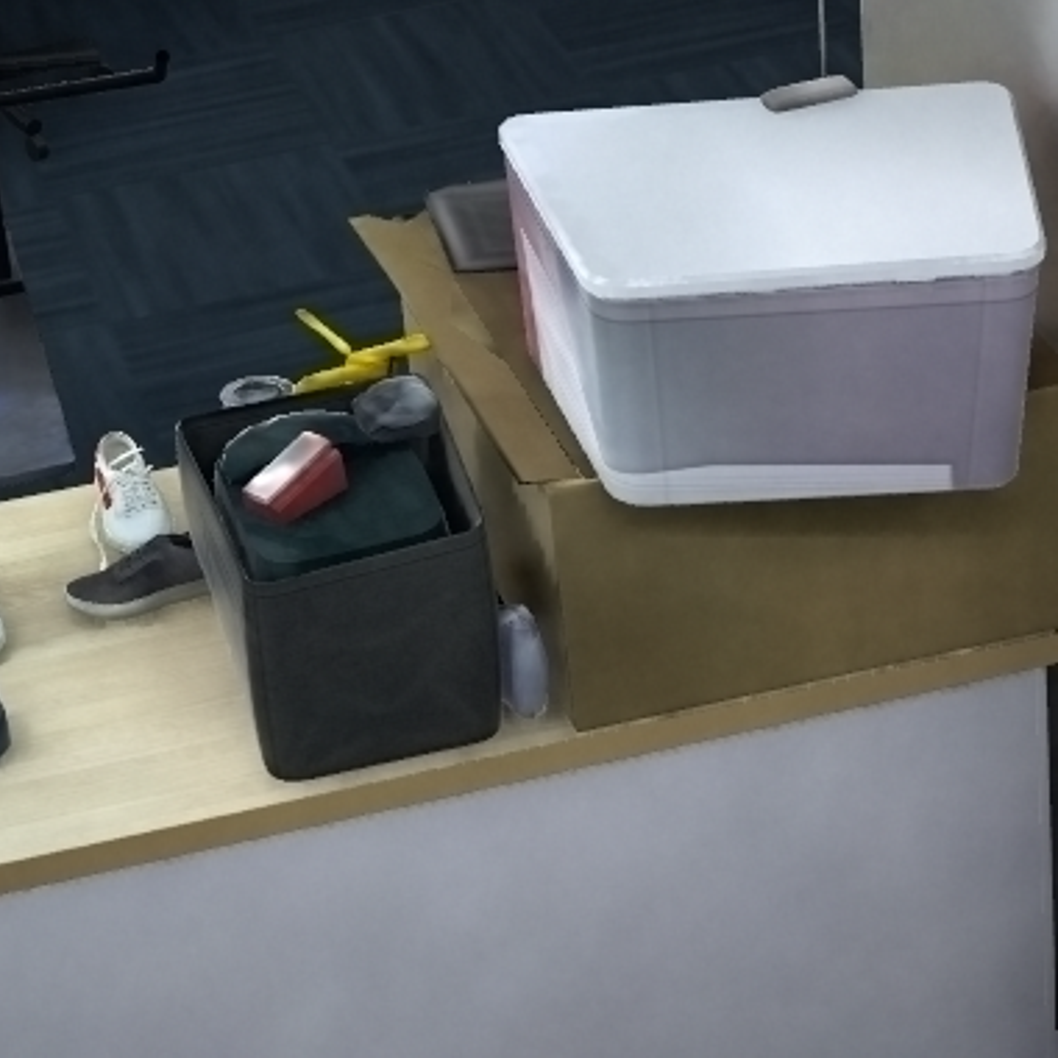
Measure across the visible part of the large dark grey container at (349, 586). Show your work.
Physical span: about 46.9 cm
Opposite edges: (308, 392), (388, 762)
Span in the image = sqrt((388 - 308)^2 + (762 - 392)^2) = 379 px
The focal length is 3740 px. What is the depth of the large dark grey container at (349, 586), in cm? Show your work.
Depth = focal length * physical span / span in the image = 3740 * 46.9 / 379 = 462.8 cm
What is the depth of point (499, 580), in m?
4.619
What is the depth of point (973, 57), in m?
4.514
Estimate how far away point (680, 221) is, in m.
4.081
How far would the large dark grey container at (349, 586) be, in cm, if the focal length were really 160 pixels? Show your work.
Depth = focal length * physical span / span in the image = 160 * 46.9 / 379 = 19.8 cm
